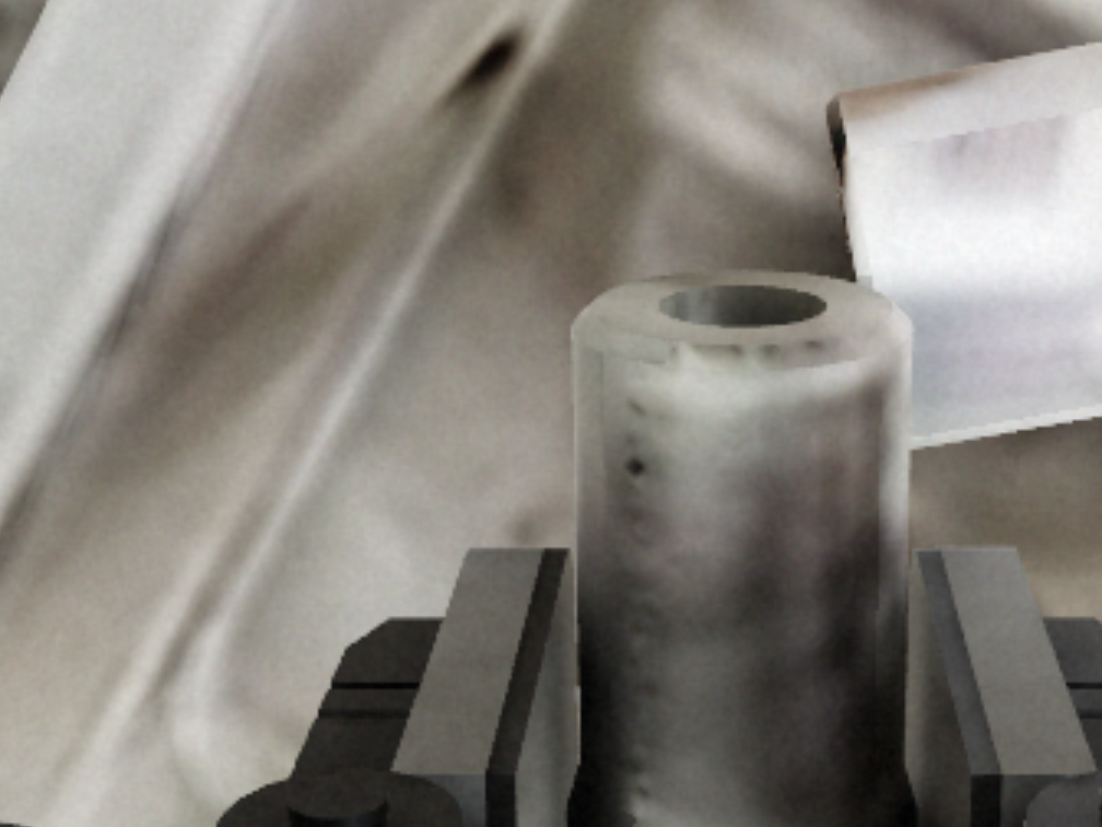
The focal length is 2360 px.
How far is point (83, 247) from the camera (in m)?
0.156
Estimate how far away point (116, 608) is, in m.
0.179
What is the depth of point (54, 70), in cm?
15.2
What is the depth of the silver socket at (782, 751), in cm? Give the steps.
Physical size ≈ 2.0 cm
Edge pixels: (580, 751), (905, 751)
Apparent size = 905 − 580 = 325 px
Depth = focal length × physical size ÷ apparent size = 2360 × 2.0 ÷ 325 = 14.5 cm
